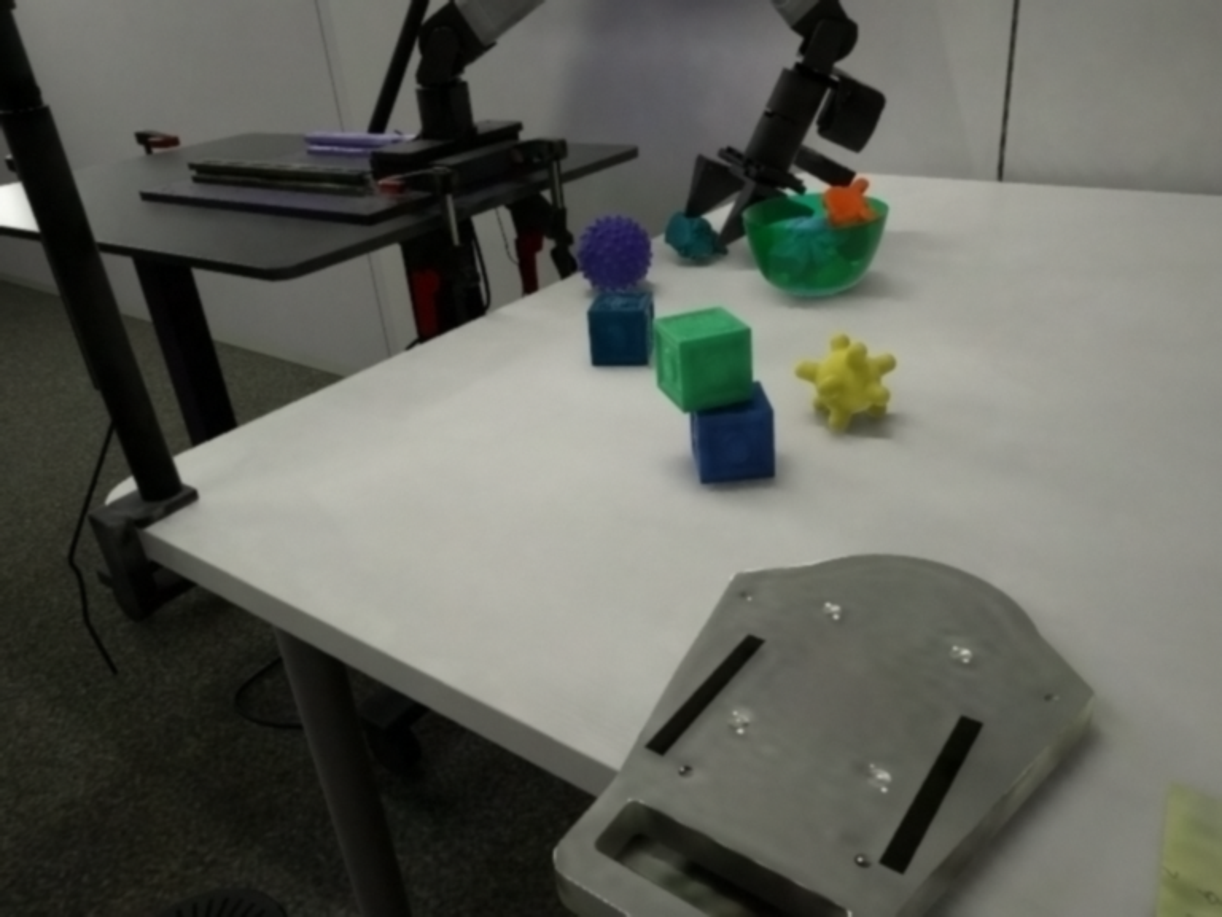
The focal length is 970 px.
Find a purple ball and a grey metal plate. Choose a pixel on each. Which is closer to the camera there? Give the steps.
Purple ball: pixel (619, 253), depth ~ 104.1 cm
Grey metal plate: pixel (829, 758), depth ~ 42.7 cm
Comparison: 42.7 < 104.1
Closer: grey metal plate
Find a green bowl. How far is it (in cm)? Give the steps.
Position in the image: (818, 265)
Edge pixels: (749, 244), (879, 244)
Apparent size = 879 - 749 = 130 px
True size ~ 13.2 cm
Depth = focal length * true size / apparent size = 970 * 13.2 / 130 = 98.5 cm
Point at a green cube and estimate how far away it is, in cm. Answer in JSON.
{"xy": [694, 346], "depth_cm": 65.2}
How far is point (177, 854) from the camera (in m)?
1.239
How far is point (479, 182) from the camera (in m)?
1.140
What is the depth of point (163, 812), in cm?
130.3
